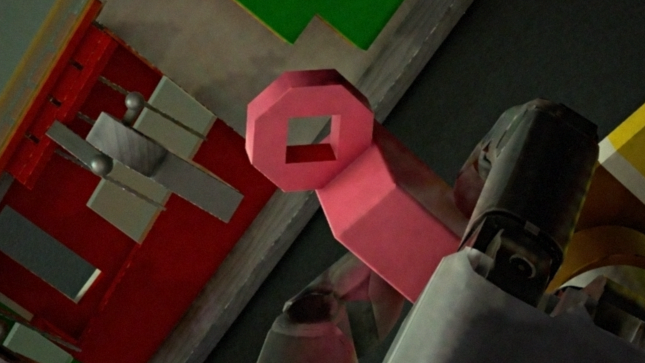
**Question:** depth of the spot at pixel column 83, row 226
(in cm) Just the number.
**Answer:** 83.6

**Question:** depth of the spot at pixel column 231, row 116
(in cm) Just the number.
**Answer:** 82.7

**Question:** depth of the spot at pixel column 560, row 289
(in cm) Just the number.
**Answer:** 41.0

**Question:** depth of the spot at pixel column 34, row 254
(in cm) Just the number.
**Answer:** 96.4

**Question:** depth of the spot at pixel column 61, row 127
(in cm) Just the number.
**Answer:** 77.3

**Question:** depth of the spot at pixel column 390, row 179
(in cm) Just the number.
**Answer:** 44.6

**Question:** Estimate the true distance between the spot at pixel column 231, row 116 and the spot at pixel column 34, row 254. (in cm) Just the number.
**Answer:** 17.6

**Question:** If I'm looking through this camera, how far away is the spot at pixel column 238, row 275? (in cm) Just the number.
**Answer:** 83.3

